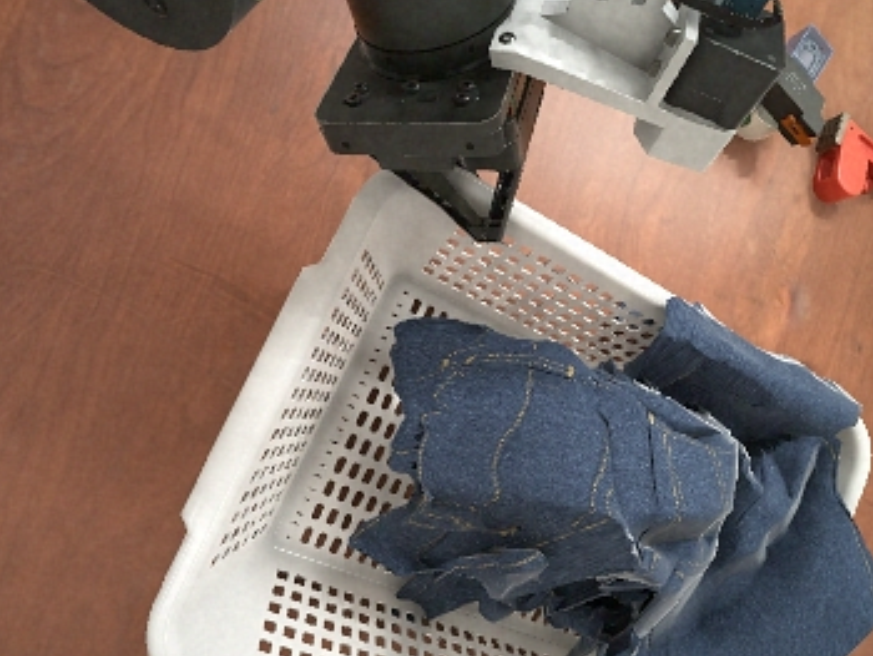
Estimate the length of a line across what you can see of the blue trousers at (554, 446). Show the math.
Real size ≈ 31.5 cm
Edges: (394, 332), (847, 655)
Apparent size = √((847 − 394)² + (655 − 332)²) = 556 px
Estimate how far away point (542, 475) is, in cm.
25.9
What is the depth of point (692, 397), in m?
0.349
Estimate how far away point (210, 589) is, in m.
0.276
